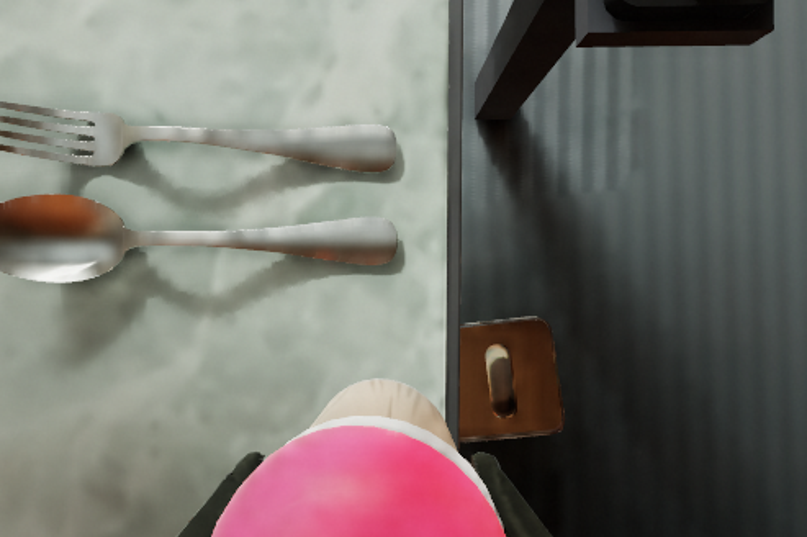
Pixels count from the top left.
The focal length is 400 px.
How far does the arm still need to advance before the fingertips are even with the silver fork seen at (359, 141)? A rough figure will do. -> Roughly 13 cm
How far laterally do the gripper fingers have to travel to be aligned with the silver spoon seen at (22, 238)? A rough figure will do. -> Left by 16 cm
Before approaching the silver fork seen at (359, 141), how far must I move horizontally and vertically to be lined up? A rough figure will do. -> Left by 1 cm, up by 5 cm
